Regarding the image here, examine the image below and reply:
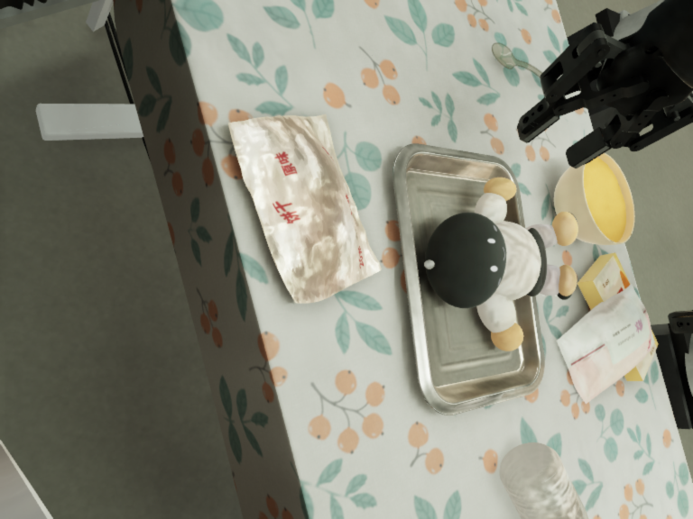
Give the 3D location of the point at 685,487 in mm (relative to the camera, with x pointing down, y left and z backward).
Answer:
(315, -468, -726)

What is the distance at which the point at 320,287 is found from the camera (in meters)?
0.414

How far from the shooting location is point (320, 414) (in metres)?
0.411

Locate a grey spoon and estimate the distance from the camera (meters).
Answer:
(503, 56), 0.655 meters

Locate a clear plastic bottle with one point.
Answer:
[538, 475]

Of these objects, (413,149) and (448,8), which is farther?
(448,8)

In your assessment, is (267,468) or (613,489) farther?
(613,489)

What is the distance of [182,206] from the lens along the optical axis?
18.26 inches

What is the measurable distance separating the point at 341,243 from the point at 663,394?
586 mm

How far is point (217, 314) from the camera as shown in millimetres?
451

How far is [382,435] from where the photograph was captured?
1.451 feet

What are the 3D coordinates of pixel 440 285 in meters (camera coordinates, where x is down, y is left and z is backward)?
(0.023, -0.085, -0.473)

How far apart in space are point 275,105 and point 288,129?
36 millimetres

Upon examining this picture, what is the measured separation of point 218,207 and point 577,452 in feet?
1.585

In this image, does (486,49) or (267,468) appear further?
(486,49)

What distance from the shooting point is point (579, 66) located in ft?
1.291

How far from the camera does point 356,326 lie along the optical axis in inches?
17.65

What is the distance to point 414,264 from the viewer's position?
1.559 feet

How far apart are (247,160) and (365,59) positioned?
19.4 cm
